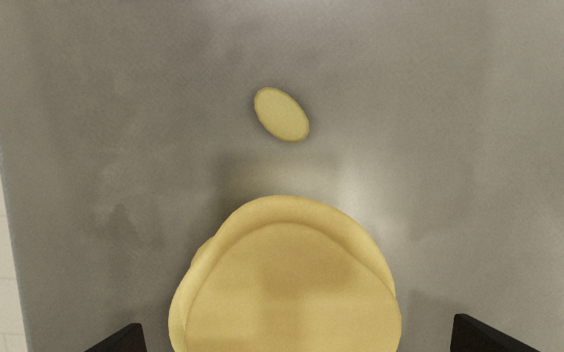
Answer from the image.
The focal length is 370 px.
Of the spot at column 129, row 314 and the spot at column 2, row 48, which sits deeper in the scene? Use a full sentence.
Comparing how far the spot at column 129, row 314 and the spot at column 2, row 48 are from the camera, the farther is the spot at column 129, row 314.
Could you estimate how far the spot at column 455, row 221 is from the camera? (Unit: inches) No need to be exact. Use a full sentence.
The spot at column 455, row 221 lies at roughly 5 inches from the camera.
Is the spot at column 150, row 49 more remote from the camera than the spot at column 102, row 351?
Yes
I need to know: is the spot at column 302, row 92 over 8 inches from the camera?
No
